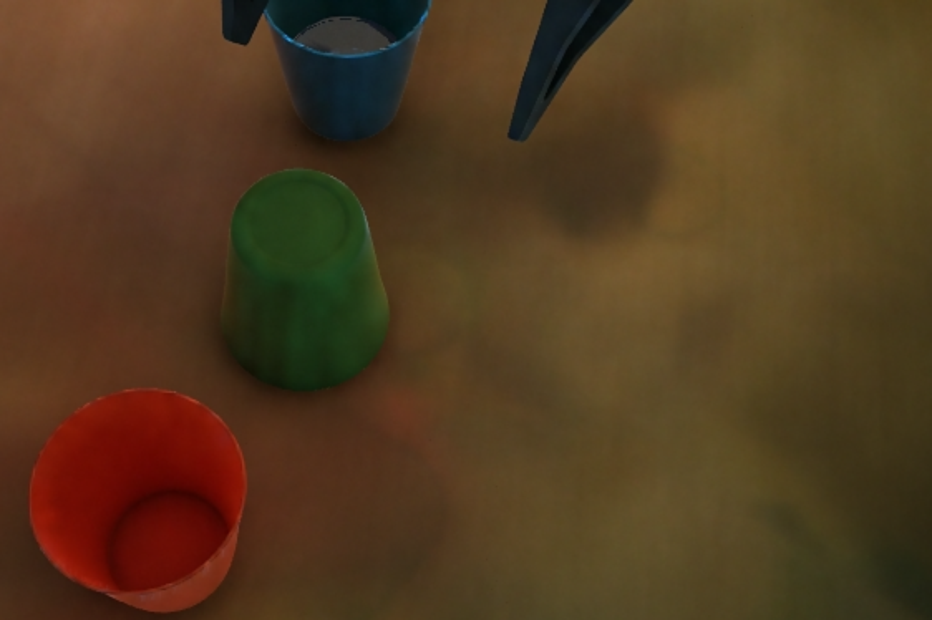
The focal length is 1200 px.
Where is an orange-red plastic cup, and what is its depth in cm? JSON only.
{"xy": [138, 523], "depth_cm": 50.2}
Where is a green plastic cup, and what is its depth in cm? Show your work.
Position in the image: (314, 280)
Endpoints: (225, 280), (381, 280)
Size in pixels = 381 - 225 = 156 px
Real size ≈ 6.5 cm
Depth = focal length * real size / size in pixels = 1200 * 6.5 / 156 = 50.0 cm
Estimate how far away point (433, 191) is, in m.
0.58
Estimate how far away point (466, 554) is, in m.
0.51
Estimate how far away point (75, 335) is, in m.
0.54
